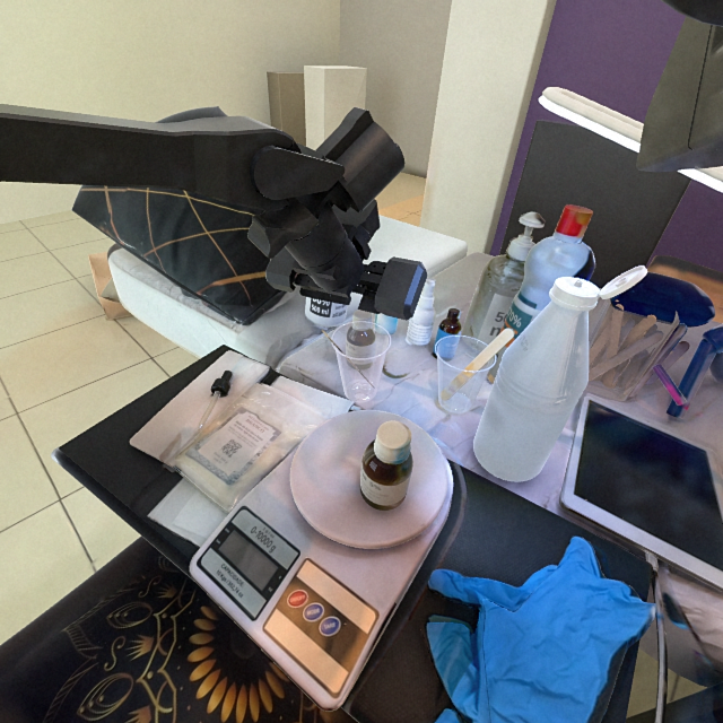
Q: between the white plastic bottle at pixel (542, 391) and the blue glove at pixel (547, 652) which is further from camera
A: The white plastic bottle, I'd say.
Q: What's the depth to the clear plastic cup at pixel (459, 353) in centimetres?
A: About 52.8 centimetres.
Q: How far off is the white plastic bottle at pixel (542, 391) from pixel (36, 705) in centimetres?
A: About 51.0 centimetres apart.
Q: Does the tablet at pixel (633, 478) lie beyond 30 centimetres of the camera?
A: yep
